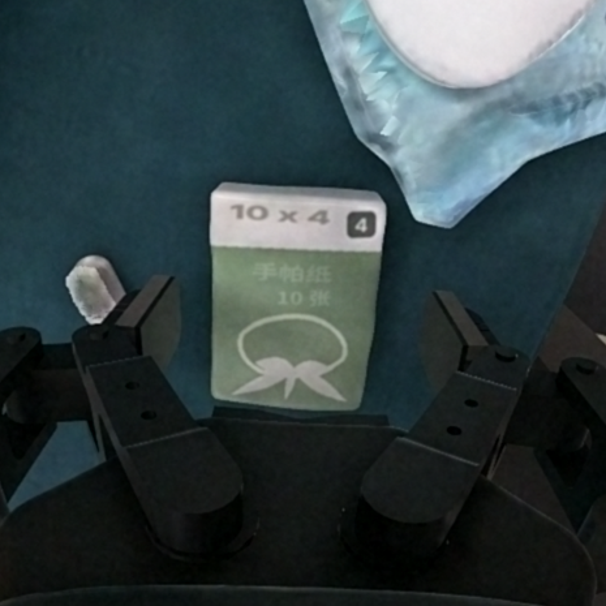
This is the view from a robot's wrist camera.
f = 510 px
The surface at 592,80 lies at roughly 115mm from the camera.
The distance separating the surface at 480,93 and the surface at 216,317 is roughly 105mm.
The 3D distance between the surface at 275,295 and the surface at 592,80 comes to 115mm.
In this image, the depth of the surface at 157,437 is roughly 70mm.
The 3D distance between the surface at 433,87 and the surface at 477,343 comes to 62mm.
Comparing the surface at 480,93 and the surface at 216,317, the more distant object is the surface at 216,317.
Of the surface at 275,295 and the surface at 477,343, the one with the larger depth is the surface at 275,295.
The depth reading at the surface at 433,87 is 112mm.
